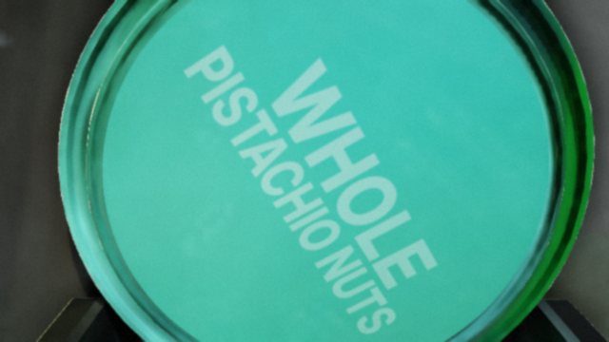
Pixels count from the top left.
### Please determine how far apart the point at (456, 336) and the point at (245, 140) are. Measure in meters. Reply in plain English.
Approximately 0.057m.

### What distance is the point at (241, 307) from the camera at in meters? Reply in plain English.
The camera is 0.076m from the point at (241, 307).

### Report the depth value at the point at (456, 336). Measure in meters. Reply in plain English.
Maybe 0.078m.

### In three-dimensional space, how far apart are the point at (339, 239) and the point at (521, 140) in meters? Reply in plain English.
Roughly 0.035m in a straight line.

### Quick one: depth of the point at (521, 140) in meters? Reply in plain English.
Close to 0.065m.

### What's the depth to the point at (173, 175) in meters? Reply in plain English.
I'd say 0.067m.

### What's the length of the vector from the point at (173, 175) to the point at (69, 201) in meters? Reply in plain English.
Roughly 0.019m.

